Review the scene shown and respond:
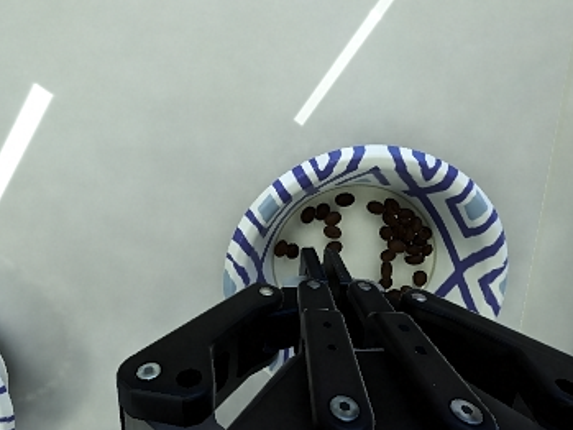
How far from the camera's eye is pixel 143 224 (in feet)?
0.645

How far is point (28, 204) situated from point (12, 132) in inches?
1.66

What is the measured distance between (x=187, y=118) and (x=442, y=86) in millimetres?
140

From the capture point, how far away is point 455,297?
19.5 centimetres

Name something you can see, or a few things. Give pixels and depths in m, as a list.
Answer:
- patterned bowl [430, 192]: 0.172 m

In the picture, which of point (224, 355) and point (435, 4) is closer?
point (224, 355)

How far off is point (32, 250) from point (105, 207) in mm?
57

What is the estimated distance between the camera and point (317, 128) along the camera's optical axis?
0.185 metres

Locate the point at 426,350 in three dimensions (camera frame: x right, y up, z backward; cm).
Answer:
(3.6, -3.5, -8.8)

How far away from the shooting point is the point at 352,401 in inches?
2.71

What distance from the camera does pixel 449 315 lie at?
0.111m

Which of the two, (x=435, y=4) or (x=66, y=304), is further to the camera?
(x=66, y=304)

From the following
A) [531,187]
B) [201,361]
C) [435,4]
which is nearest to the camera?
[201,361]

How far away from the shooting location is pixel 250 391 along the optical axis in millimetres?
236

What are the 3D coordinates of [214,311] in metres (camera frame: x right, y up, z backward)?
(-0.023, -0.030, -0.102)

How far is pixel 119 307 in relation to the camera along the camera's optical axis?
21.2cm

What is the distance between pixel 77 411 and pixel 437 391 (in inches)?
10.52

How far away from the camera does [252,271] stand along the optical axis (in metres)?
0.179
